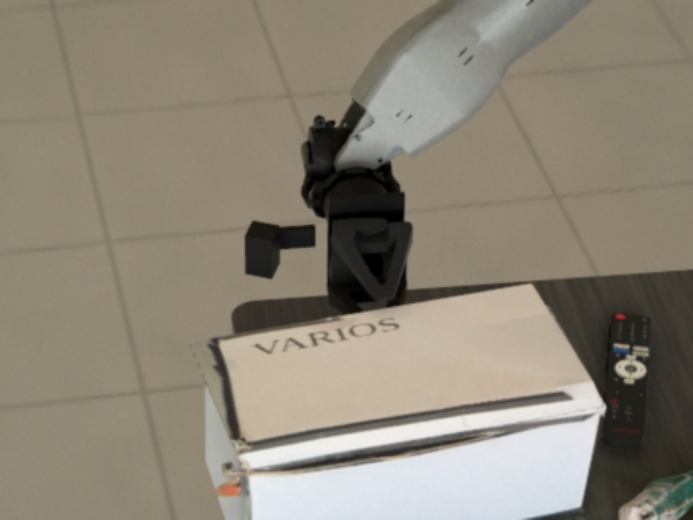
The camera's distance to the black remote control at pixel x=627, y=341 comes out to 1.94 m.
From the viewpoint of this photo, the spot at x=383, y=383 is 1.70 m away.
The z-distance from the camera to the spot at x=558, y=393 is 1.70 m.
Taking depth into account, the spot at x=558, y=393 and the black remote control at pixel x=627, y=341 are 0.26 m apart.
